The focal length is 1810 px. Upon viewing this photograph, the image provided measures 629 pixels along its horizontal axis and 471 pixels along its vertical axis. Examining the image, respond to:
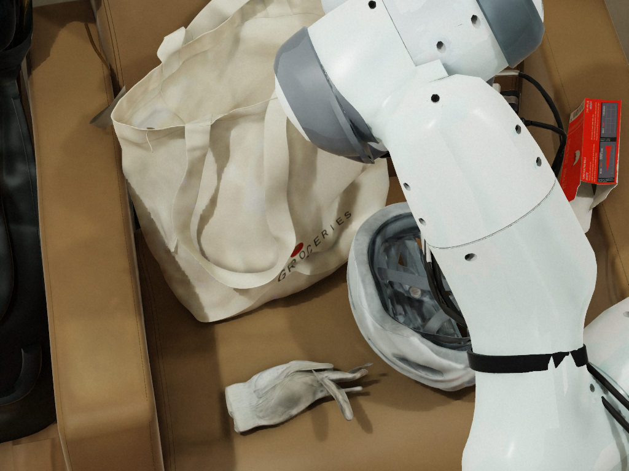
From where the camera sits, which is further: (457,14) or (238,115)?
(238,115)

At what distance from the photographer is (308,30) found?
55.41 inches

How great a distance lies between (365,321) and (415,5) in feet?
2.87

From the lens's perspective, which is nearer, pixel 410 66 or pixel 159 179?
pixel 410 66

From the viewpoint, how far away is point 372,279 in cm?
219.8

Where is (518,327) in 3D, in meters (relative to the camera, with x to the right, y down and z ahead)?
(0.153, 0.069, 1.354)

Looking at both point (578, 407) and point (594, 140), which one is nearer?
point (578, 407)

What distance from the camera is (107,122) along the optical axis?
222.0 centimetres

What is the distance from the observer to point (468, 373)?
2.17 meters

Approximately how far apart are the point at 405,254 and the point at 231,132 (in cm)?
29.8

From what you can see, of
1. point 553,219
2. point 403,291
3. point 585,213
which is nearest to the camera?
point 553,219

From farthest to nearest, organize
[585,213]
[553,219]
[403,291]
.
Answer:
[403,291] → [585,213] → [553,219]

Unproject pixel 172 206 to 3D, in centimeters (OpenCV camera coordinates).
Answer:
(-17.1, -3.5, 217.7)

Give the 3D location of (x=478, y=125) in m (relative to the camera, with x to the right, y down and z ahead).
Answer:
(0.119, -0.080, 1.313)

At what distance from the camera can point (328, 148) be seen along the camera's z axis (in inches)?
55.36

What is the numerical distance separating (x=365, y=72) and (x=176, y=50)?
87.2 cm

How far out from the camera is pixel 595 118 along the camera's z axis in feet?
7.17

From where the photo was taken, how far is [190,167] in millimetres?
2143

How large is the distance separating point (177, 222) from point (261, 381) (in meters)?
0.23

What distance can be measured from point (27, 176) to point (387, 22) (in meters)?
1.13

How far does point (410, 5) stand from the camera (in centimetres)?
136.7

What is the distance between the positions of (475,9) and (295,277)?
3.253 ft

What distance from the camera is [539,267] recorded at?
4.391 feet
